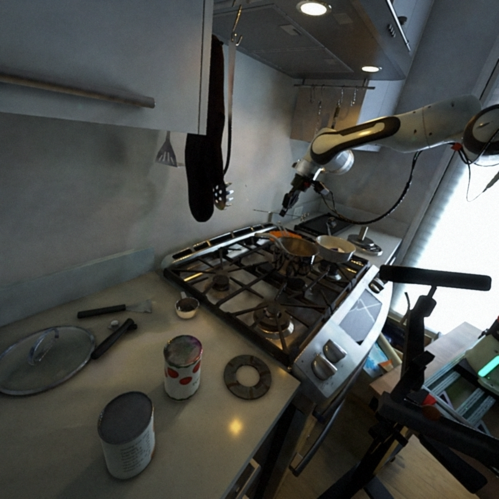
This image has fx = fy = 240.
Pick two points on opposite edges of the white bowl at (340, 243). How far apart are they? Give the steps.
True span ~ 16.4 cm
Edges: (315, 243), (352, 255)
Span in pixels = sqrt((352 - 315)**2 + (255 - 243)**2) = 39 px
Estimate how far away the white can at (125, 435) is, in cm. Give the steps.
True span ~ 8.7 cm
Edges: (99, 437), (154, 434)
Span in pixels = sqrt((154 - 99)**2 + (437 - 434)**2) = 55 px
Depth = focal length * true span / span in pixels = 240 * 8.7 / 55 = 38.0 cm
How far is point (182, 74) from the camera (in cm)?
41.3
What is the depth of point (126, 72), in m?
0.35
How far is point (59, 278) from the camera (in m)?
0.67
